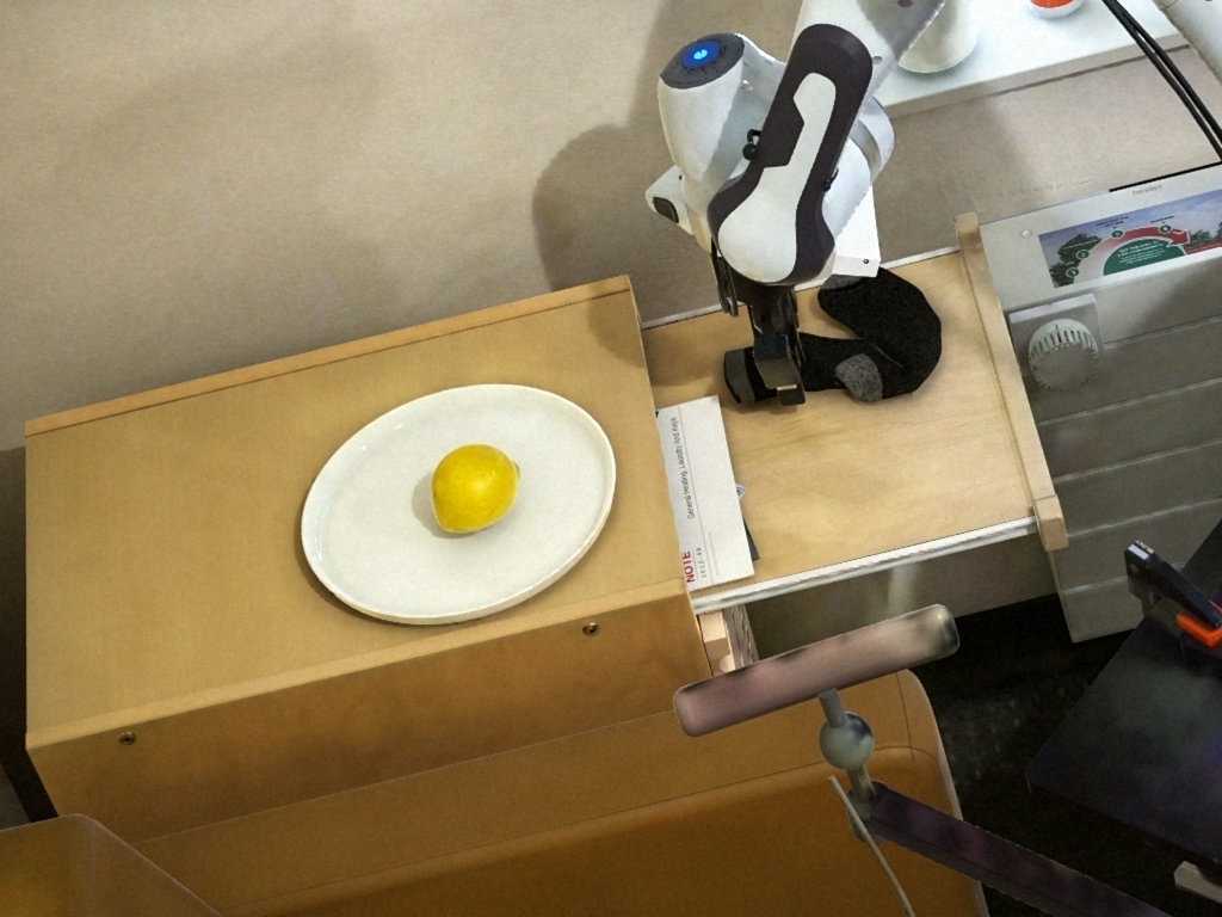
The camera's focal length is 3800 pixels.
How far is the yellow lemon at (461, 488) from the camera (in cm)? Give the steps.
Physical size: about 7.0 cm
Edge pixels: (431, 488), (517, 488)
Apparent size = 517 - 431 = 86 px
Depth = focal length * physical size / apparent size = 3800 * 7.0 / 86 = 309.3 cm
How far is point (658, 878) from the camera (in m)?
2.939
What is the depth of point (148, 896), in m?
2.810
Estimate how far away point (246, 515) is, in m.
3.169
